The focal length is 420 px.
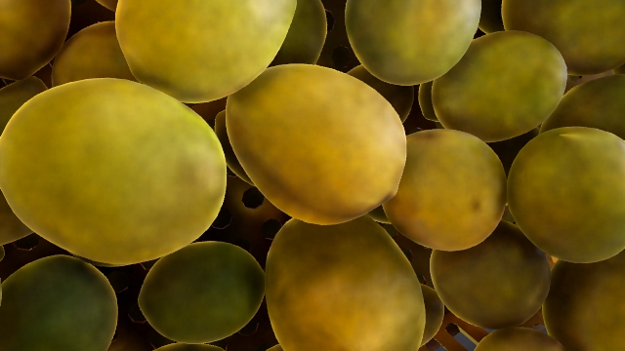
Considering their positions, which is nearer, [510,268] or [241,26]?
[241,26]

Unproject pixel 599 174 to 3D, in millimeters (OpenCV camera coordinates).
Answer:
(88, 0, 129)

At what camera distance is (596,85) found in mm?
170

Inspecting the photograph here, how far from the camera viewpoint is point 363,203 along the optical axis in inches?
5.49

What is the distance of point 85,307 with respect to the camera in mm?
159

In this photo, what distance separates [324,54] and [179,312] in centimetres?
13.7

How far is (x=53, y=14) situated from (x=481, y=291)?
0.188 meters

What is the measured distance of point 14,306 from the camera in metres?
0.150

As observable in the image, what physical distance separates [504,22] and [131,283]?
8.27 inches

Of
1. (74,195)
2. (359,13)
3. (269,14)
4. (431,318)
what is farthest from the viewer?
(431,318)

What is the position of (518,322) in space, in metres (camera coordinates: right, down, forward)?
(0.084, 0.060, 0.172)

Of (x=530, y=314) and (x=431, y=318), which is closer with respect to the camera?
(x=530, y=314)

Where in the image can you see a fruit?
[304,122]

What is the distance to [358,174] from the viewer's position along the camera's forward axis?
13.1cm

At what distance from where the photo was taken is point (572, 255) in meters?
0.145

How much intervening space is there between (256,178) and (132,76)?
6.2cm

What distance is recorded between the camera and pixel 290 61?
165mm

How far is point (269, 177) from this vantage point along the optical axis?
13.6 centimetres
